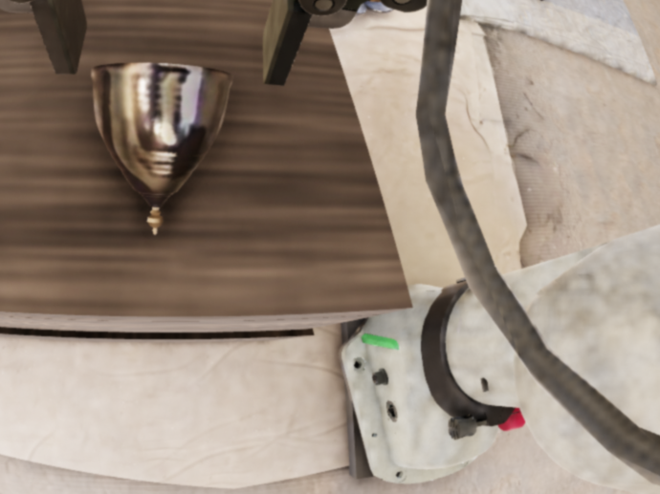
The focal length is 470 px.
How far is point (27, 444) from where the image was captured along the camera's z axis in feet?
1.273

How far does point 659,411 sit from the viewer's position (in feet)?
0.422

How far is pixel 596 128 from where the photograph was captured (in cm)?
75.1

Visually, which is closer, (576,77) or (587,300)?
(587,300)

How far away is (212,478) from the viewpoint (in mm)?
443

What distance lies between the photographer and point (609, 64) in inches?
32.18

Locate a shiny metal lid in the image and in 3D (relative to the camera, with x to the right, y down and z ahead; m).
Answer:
(176, 109), at (-0.048, -0.043, 0.137)

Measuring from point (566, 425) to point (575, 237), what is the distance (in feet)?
1.957

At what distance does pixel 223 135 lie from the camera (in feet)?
0.610

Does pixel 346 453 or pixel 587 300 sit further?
pixel 346 453

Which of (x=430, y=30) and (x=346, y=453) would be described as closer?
(x=430, y=30)

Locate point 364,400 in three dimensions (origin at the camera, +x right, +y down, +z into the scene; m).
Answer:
(0.037, 0.159, 0.472)

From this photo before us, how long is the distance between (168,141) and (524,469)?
2.039 feet

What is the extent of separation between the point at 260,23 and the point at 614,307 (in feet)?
0.633

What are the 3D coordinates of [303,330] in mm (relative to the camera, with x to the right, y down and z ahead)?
(-19, 62, 346)

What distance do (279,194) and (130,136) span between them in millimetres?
67

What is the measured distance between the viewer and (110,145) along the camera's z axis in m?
0.145

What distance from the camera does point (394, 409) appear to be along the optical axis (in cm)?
44.5
